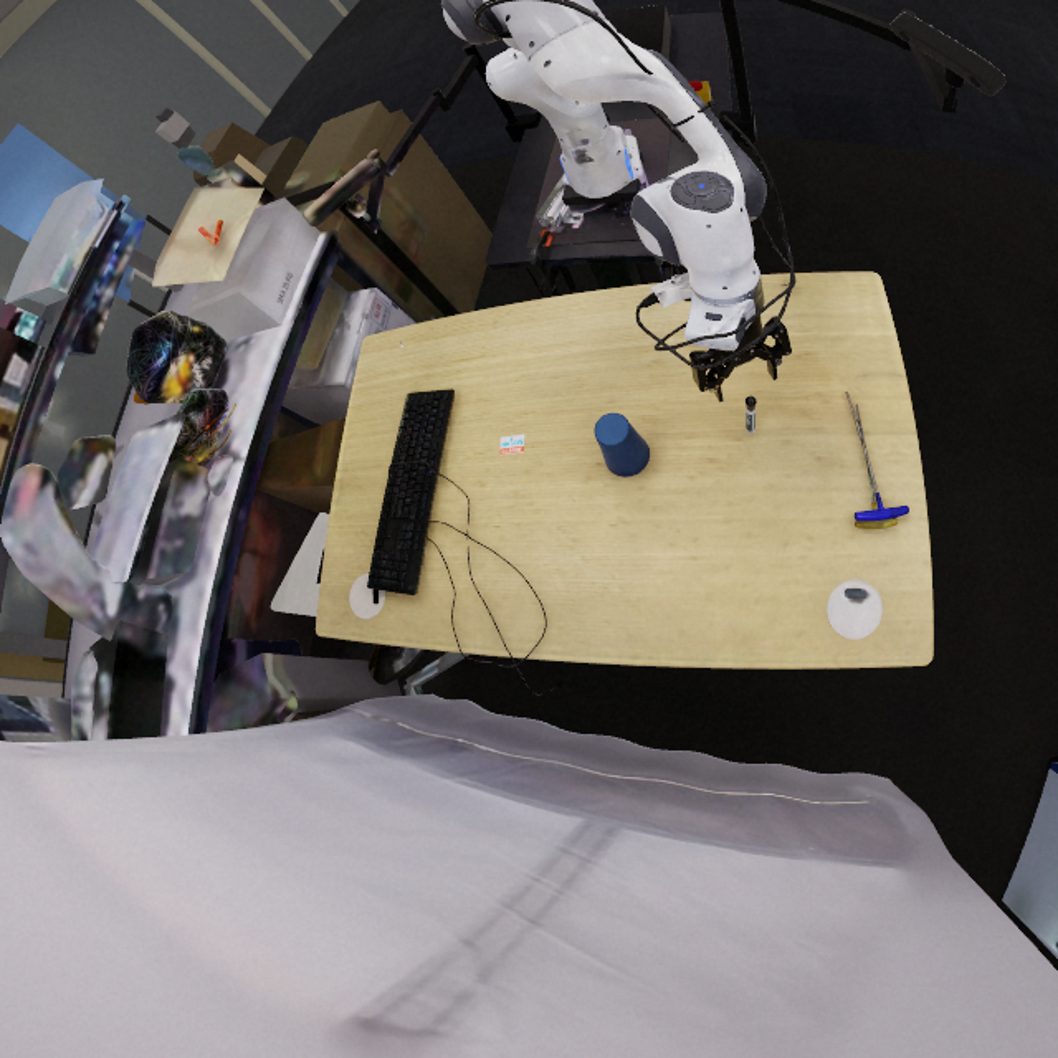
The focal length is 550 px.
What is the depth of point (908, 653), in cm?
72.0
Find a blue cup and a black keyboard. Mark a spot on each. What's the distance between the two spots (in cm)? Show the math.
Blue cup: pixel (629, 445), depth ≈ 87.9 cm
Black keyboard: pixel (412, 460), depth ≈ 113.2 cm
Difference in the image plane ≈ 41.0 cm
Depth difference = 113.2 - 87.9 = 25.3 cm
Distance = sqrt(difference in the image plane^2 + depth difference^2) = sqrt(41.0^2 + 25.3^2) = 48.2 cm
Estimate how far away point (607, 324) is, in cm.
106.0
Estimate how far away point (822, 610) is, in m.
0.793
